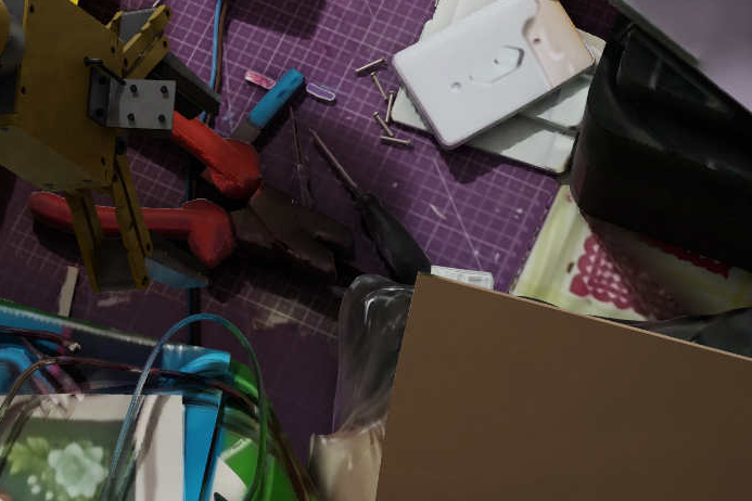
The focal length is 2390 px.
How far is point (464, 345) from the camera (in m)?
1.273
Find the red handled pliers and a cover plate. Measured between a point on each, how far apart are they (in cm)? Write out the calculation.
Red handled pliers: at (206, 233), depth ≈ 150.2 cm
Cover plate: at (513, 50), depth ≈ 155.0 cm
Gap across the image ≈ 23.2 cm
Depth gap = 155.0 − 150.2 = 4.8 cm
Straight-line distance = √(gap across the image² + depth gap²) = √(23.2² + 4.8²) = 23.7 cm
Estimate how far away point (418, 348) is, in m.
1.280
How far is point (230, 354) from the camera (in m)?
1.497
